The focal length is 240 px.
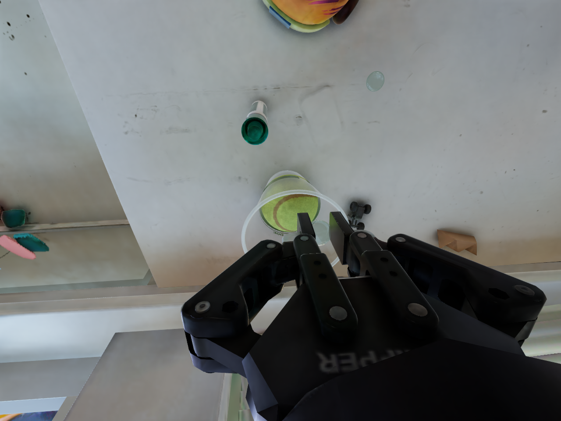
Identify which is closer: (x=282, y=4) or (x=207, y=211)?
(x=282, y=4)

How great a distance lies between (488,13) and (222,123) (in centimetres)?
27.9

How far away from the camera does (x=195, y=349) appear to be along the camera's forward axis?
0.086 m

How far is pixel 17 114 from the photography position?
17.43 inches

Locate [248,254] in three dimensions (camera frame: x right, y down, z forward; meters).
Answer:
(-0.016, 0.021, 0.116)

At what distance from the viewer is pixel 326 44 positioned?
233 mm

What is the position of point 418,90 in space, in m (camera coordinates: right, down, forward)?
(0.148, -0.129, 0.258)

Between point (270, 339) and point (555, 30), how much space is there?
0.388 meters

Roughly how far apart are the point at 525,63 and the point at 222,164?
0.341 meters

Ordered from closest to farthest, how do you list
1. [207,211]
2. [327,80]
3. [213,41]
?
[213,41]
[327,80]
[207,211]

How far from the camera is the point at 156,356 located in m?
0.284

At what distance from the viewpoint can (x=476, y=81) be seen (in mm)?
257

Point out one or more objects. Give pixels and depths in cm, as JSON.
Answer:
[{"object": "small black toy", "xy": [366, 209], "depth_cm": 31.2}, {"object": "glass bead", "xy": [372, 79], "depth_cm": 24.3}]

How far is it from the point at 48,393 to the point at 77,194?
380 mm

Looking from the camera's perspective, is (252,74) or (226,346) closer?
(226,346)

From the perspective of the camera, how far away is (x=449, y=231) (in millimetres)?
354

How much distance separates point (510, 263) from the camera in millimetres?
394

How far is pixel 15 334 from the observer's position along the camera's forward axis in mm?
305
